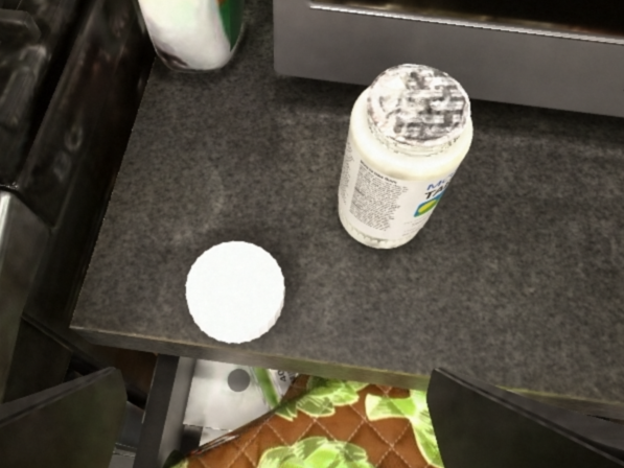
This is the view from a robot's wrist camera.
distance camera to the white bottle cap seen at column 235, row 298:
28 cm
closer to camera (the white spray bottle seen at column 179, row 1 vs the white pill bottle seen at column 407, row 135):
the white pill bottle
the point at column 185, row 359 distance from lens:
36 cm
